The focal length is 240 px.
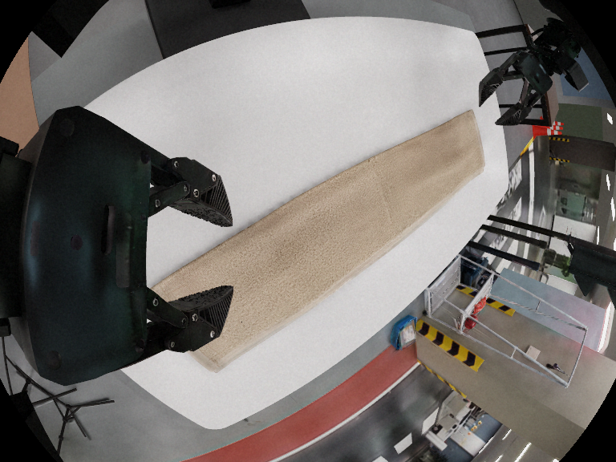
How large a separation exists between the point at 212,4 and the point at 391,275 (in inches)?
38.97

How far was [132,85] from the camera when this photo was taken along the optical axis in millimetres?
187

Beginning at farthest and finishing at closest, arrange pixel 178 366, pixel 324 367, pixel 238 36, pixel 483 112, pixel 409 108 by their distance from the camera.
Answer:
pixel 483 112 > pixel 324 367 > pixel 409 108 > pixel 178 366 > pixel 238 36

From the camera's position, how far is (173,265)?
0.261 m

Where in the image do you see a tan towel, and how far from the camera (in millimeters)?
(276, 263), 312 millimeters

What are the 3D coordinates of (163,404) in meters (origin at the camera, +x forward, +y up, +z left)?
(1.067, -1.173, 0.978)

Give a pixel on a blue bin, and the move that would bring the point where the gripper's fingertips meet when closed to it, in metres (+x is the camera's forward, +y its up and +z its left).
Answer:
(403,323), offset (1.584, -0.766, -0.879)

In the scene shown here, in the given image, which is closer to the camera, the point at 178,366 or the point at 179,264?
the point at 179,264

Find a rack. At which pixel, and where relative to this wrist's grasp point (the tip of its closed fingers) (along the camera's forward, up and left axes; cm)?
(435, 293), offset (152.7, -50.6, -113.6)

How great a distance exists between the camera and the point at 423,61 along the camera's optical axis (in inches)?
14.10

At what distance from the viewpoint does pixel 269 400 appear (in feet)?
1.253

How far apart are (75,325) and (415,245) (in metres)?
0.497

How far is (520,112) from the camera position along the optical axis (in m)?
0.286

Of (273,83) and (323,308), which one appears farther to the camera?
(323,308)

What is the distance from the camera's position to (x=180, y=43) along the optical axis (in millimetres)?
508

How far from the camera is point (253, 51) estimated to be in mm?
238

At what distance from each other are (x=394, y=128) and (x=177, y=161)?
359 millimetres

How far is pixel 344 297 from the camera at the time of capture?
39.1 cm

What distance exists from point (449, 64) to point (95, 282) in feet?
2.218

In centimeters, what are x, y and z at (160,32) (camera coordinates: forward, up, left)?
(46.1, 64.8, 48.3)
